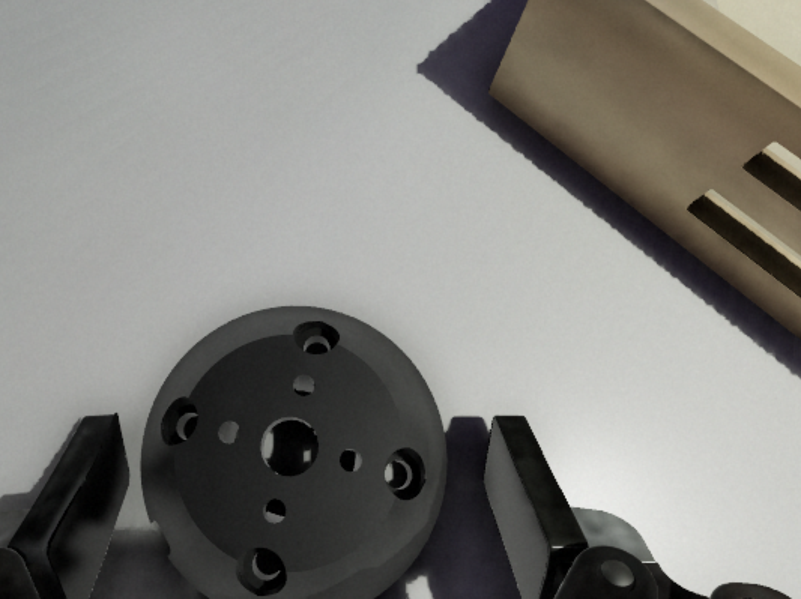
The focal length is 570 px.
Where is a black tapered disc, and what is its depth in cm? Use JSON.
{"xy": [343, 524], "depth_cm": 11.2}
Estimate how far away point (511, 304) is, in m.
0.15
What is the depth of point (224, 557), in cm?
11.2
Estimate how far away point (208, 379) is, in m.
0.12
